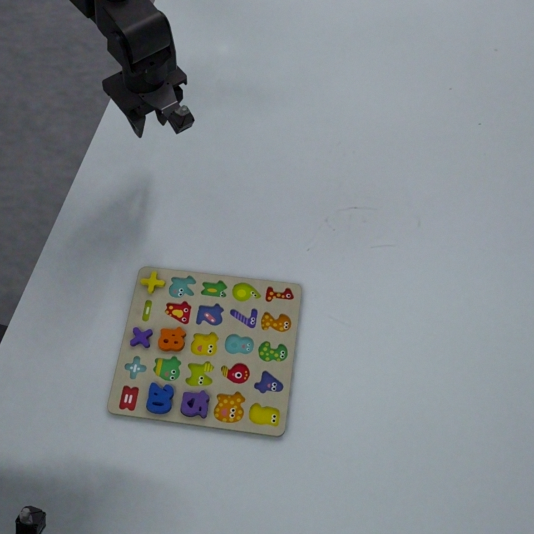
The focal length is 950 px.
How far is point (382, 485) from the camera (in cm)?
113.9
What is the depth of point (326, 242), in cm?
133.6
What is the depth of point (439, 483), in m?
1.137
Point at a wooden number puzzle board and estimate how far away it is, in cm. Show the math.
Position in the image: (248, 323)
Edges: (122, 340), (293, 361)
Size in the image = √((293 - 122)² + (361 - 340)²) = 172 px
Physical size ≈ 22.8 cm
Depth = focal length × physical size / size in the image = 950 × 22.8 / 172 = 125.9 cm
